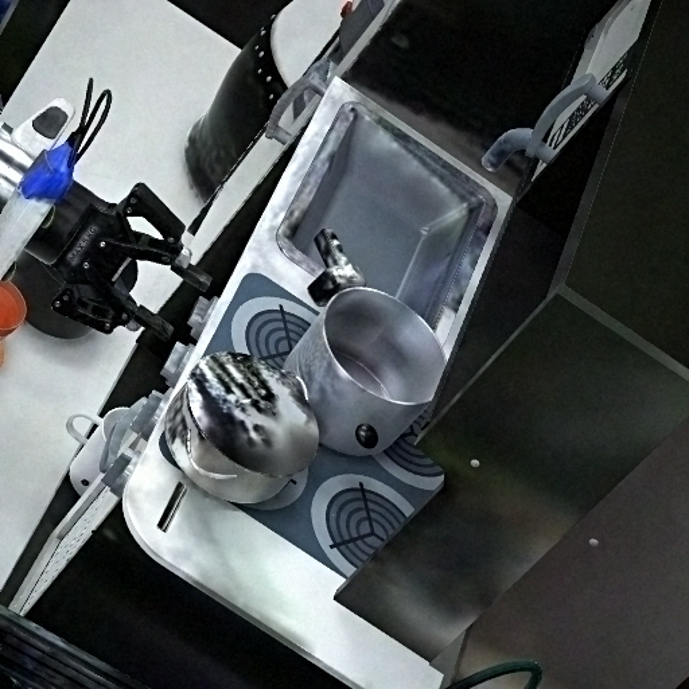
Seen from the camera, the grey pot at column 372, row 342 lies at a depth of 227 cm.
Looking at the point at column 482, row 248 and the metal pot at column 228, row 413, the camera sits closer to the metal pot at column 228, row 413.
From the viewpoint of this photo, the point at column 516, row 405 is 192 cm away.
The camera sees the point at column 102, row 168 at a depth of 307 cm.
